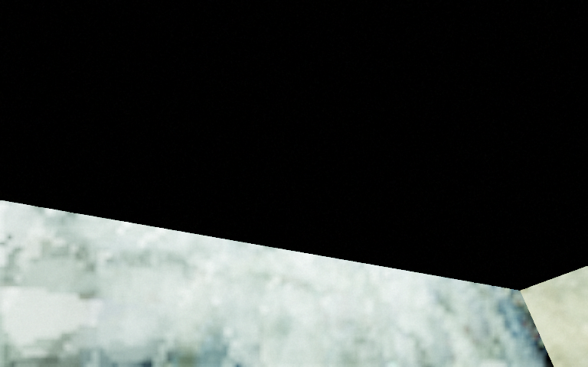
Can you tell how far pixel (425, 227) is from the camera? 1.029 m.
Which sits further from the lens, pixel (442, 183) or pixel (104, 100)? Pixel (442, 183).
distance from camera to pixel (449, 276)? 1.360 m.
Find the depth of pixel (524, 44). 0.563 m.
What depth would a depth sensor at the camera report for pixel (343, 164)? 0.770 m.
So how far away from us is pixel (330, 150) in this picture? 0.731 m.
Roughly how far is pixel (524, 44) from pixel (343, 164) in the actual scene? 0.355 m.
